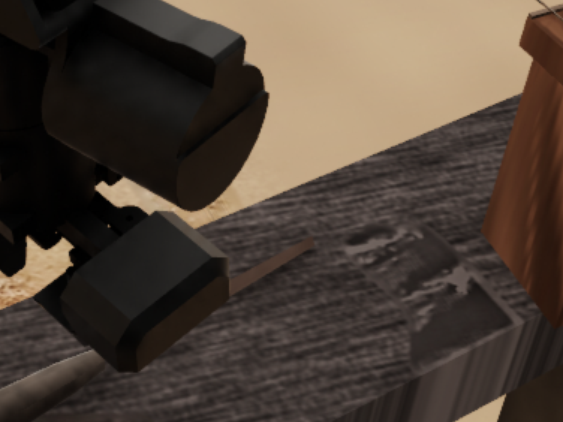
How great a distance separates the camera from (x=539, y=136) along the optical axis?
907 millimetres

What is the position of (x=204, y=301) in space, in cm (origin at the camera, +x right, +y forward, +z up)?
(-3.1, 68.4, -3.6)

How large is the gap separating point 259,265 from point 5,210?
0.25 m

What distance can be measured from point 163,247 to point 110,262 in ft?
0.07

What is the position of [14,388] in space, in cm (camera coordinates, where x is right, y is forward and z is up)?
(-12.8, 81.0, -8.5)

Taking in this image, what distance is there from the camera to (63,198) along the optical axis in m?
0.69

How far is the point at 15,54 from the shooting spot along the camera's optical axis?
615mm

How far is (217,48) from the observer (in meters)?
0.58

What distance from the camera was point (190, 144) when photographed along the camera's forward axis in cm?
58.9

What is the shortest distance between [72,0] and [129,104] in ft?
0.14

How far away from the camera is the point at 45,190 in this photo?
679 mm

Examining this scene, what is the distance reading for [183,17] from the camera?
1.955 feet

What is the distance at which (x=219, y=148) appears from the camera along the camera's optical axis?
60.7 centimetres
